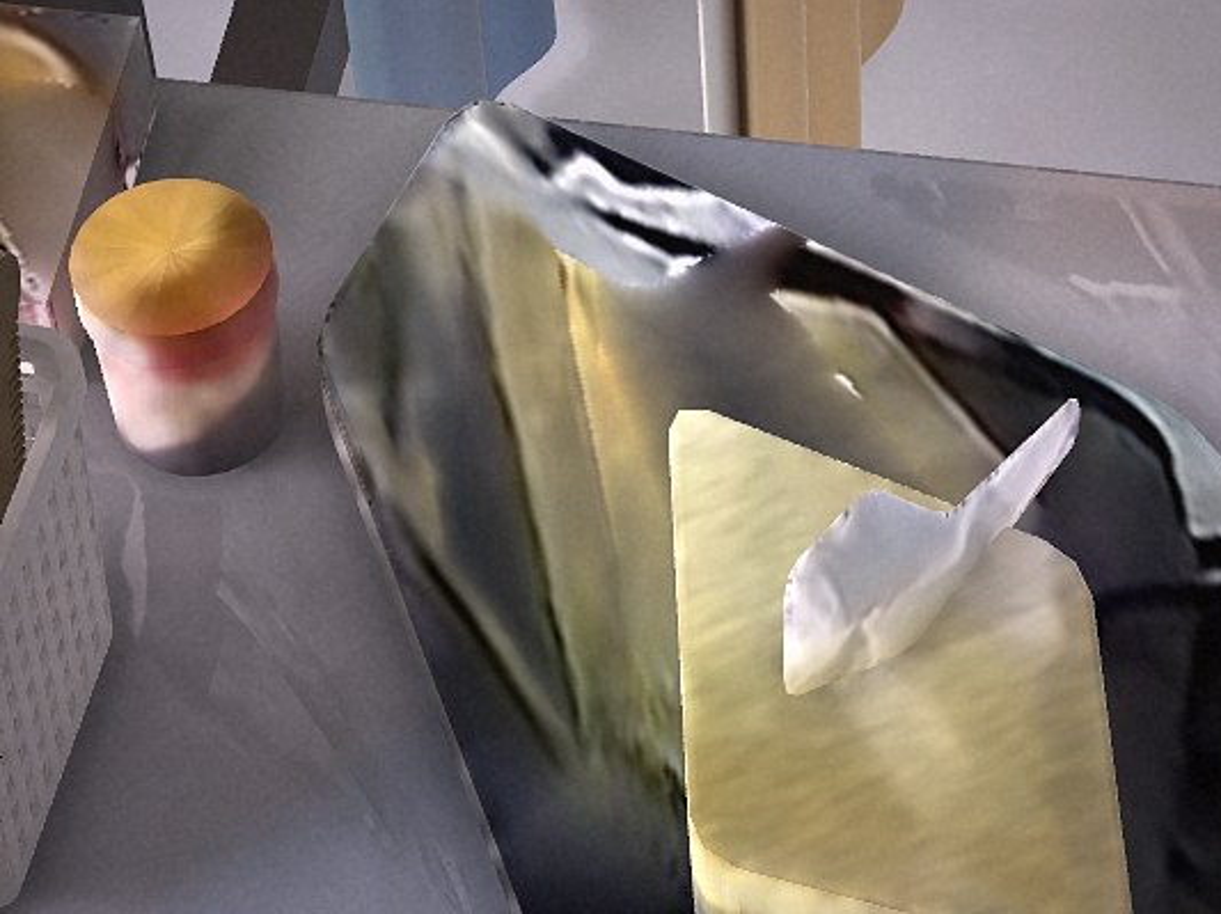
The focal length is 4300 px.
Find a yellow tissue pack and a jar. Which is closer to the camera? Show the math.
Yellow tissue pack: pixel (864, 763), depth ≈ 105.8 cm
Jar: pixel (223, 436), depth ≈ 120.2 cm
Comparison: 105.8 < 120.2
Closer to the camera: yellow tissue pack
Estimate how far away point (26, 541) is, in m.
1.062
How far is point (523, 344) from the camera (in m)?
1.204
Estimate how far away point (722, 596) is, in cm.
108.9
